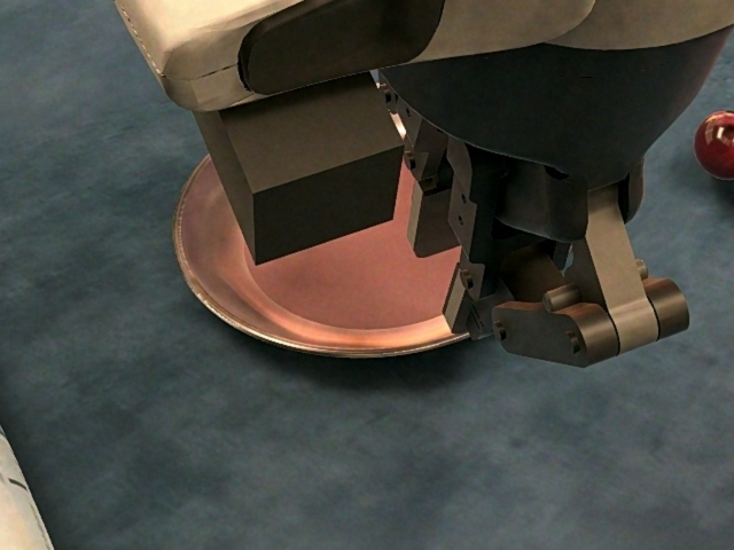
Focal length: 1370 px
Q1. Between point (721,526) and point (92,224), what's closest to the camera?
A1. point (721,526)

Q2. Between point (118,510) and point (295,171), what's closest to the camera?
A2. point (295,171)

Q3. Between point (219,282) and point (22,513), what's closest to the camera?
A3. point (22,513)

